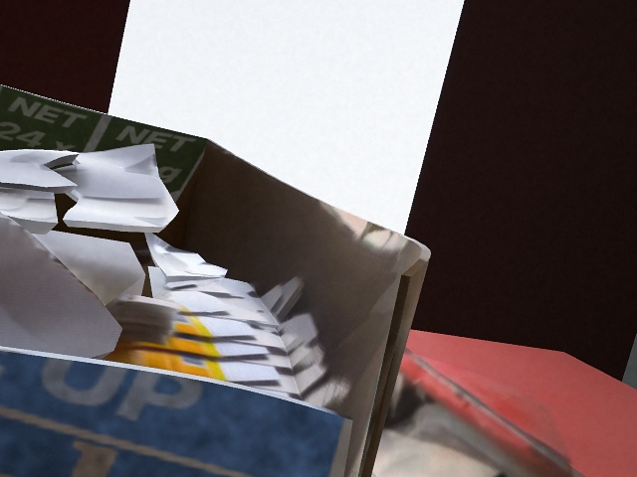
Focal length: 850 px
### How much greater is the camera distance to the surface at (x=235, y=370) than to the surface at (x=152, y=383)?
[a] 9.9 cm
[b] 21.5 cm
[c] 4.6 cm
b

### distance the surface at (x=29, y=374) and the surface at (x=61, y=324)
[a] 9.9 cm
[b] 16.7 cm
a

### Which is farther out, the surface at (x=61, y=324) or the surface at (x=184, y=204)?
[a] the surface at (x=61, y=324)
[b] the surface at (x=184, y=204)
b

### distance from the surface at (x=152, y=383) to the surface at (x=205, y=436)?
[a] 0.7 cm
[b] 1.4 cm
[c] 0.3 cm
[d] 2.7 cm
d

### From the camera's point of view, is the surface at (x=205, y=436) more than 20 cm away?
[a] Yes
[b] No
a

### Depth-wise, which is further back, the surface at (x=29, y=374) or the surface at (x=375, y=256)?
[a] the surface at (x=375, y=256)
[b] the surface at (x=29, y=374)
a

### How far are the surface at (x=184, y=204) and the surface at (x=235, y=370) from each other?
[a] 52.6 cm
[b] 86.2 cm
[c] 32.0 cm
c

